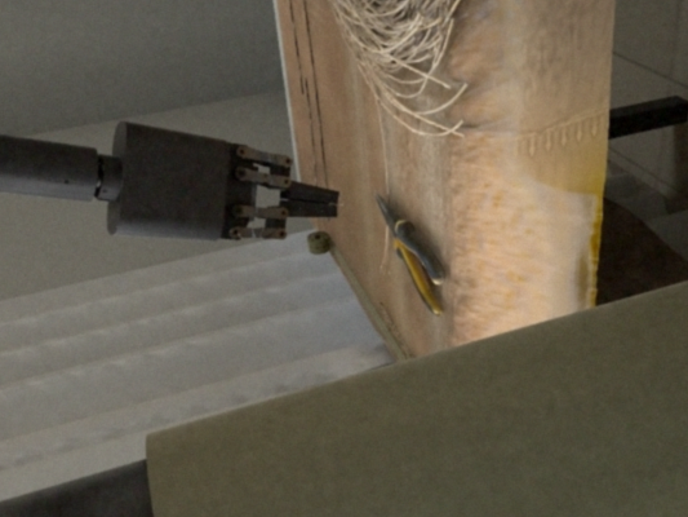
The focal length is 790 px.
(1) Is the green measuring tape seen at column 314, row 243 in excess of 1.6 metres from the lens? True or false?
Solution: false
(2) How far away does the point at column 473, row 374 sit from the point where this was shot, in m? Reply in plain English.
Solution: About 0.331 metres.
(3) Along the viewing direction, how far away is the point at column 444, row 171, in m? Reply in plain English.
Solution: I'd say 0.621 metres.
(4) What's the depth to the point at column 41, row 118, in m? Reply in plain English.
Solution: Around 2.094 metres.
(5) Tell me which of the point at column 36, row 268 and the point at column 677, row 319 is more distant from the lens. Reply in plain English.
Solution: The point at column 36, row 268.
(6) Do you think the point at column 71, row 508 or the point at column 316, row 89 is closer to the camera? Reply in plain English.
Solution: The point at column 71, row 508 is nearer the lens.
